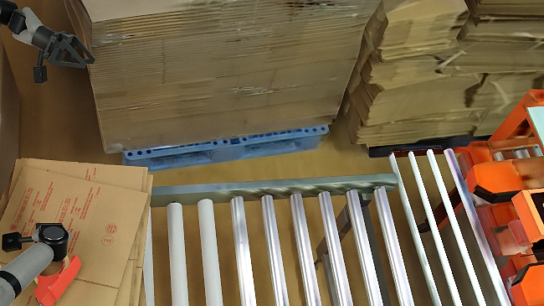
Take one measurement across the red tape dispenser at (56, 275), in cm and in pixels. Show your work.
Real span ~ 14.5 cm
Edge pixels: (36, 300), (74, 255)
Span in the image = sqrt((74 - 36)**2 + (300 - 255)**2) = 59 px
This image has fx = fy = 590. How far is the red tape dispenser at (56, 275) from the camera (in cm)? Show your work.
Distance = focal length * real span / span in the image = 590 * 14.5 / 59 = 145.0 cm
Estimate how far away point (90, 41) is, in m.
1.945
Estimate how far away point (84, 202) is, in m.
1.654
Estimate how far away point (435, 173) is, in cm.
208.4
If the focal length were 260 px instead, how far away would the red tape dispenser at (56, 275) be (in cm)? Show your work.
Distance = focal length * real span / span in the image = 260 * 14.5 / 59 = 63.9 cm
